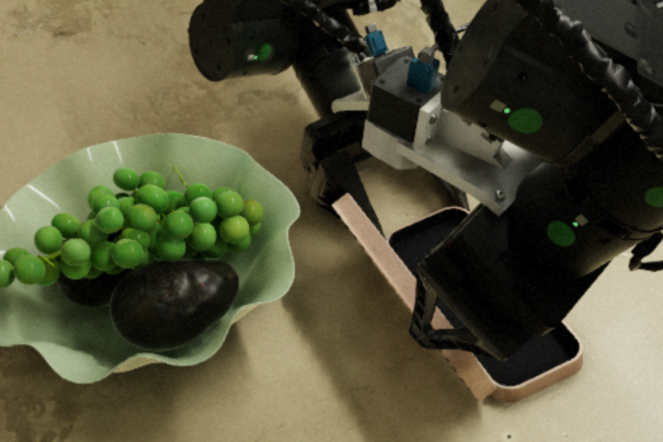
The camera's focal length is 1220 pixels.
Width-wise, the black avocado at 154,318 comes in at 5.9 cm.
The maximum extent of the black avocado at 154,318 is roughly 8.4 cm.
